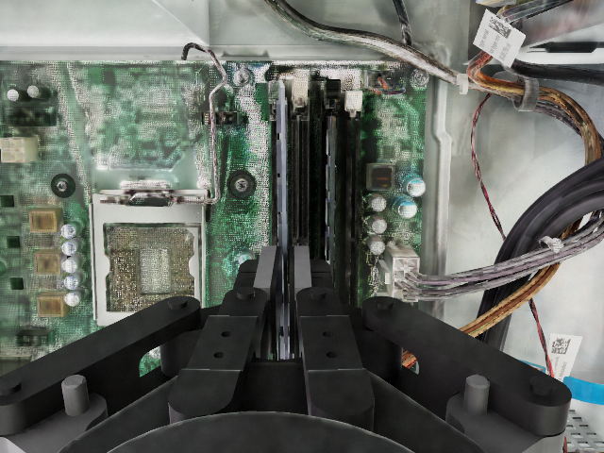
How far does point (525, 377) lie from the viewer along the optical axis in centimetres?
13.1

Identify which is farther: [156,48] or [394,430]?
[156,48]

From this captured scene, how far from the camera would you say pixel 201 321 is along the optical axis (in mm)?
165

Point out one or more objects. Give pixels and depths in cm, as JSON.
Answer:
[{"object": "orange power wires", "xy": [504, 306], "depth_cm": 21.2}, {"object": "memory module", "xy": [328, 178], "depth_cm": 22.9}]

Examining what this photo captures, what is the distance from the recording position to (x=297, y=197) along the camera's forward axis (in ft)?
0.825

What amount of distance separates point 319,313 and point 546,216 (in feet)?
0.325

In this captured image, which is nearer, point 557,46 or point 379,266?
point 557,46

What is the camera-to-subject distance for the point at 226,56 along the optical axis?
0.826 ft

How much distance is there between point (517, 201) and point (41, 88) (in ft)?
0.674

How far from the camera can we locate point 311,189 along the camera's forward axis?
25.5 cm

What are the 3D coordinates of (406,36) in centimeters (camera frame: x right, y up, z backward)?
(4.3, 7.8, -24.9)

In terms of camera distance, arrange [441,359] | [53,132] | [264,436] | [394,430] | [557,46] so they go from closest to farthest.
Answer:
[264,436], [394,430], [441,359], [557,46], [53,132]

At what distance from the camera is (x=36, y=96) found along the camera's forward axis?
0.237m

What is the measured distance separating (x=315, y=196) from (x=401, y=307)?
102 millimetres

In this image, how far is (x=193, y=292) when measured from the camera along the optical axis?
26.0 centimetres

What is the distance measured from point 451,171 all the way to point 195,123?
0.112 m

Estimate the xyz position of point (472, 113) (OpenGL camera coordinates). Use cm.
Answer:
(7.3, 4.9, -26.0)

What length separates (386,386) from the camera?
0.130 metres
